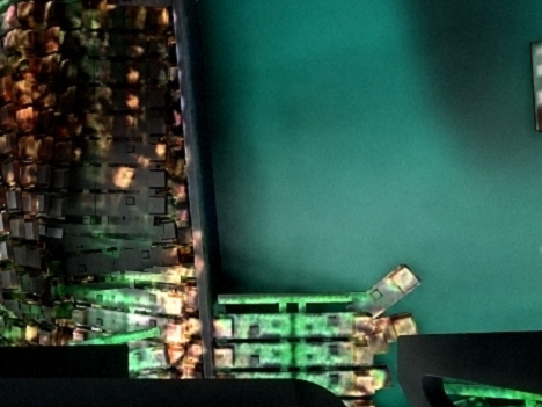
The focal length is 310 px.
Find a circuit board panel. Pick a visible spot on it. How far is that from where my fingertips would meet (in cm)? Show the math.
Where the fingertips would meet: at (262, 362), depth ≈ 9.9 cm
Circuit board panel: at (239, 358), depth ≈ 13.0 cm
Forward = object depth - fingertip depth = 13.0 - 9.9 = 3.1 cm
Right of the fingertips ≈ -0.9 cm
Down from the fingertips ≈ 1.2 cm
Distance = sqrt(forward^2 + right^2 + down^2) = sqrt(3.1^2 + (-0.9)^2 + 1.2^2) = 3.4 cm
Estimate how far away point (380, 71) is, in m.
0.13
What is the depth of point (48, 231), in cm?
14.0
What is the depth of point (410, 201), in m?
0.13
